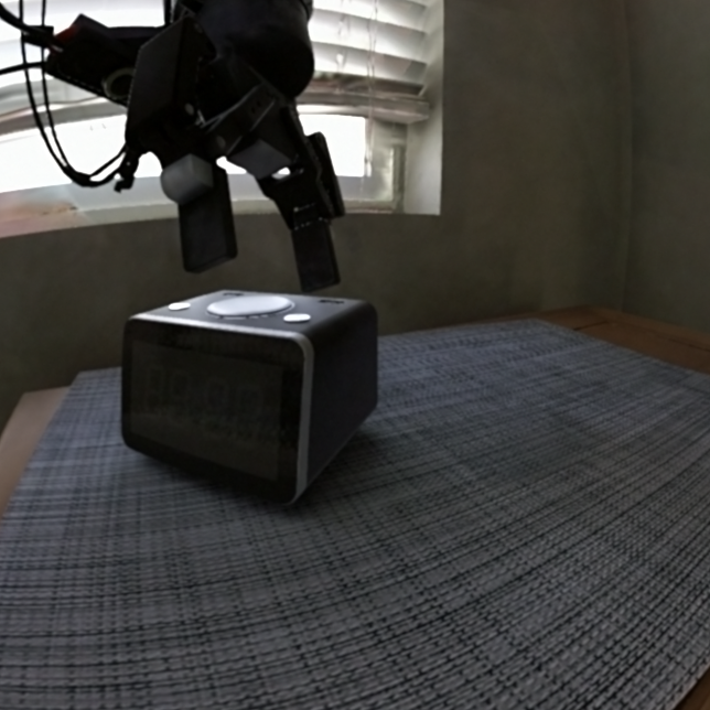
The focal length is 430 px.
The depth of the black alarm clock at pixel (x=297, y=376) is 0.144 m.
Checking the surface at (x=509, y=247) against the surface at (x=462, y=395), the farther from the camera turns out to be the surface at (x=509, y=247).
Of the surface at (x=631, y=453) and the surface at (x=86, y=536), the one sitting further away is the surface at (x=631, y=453).
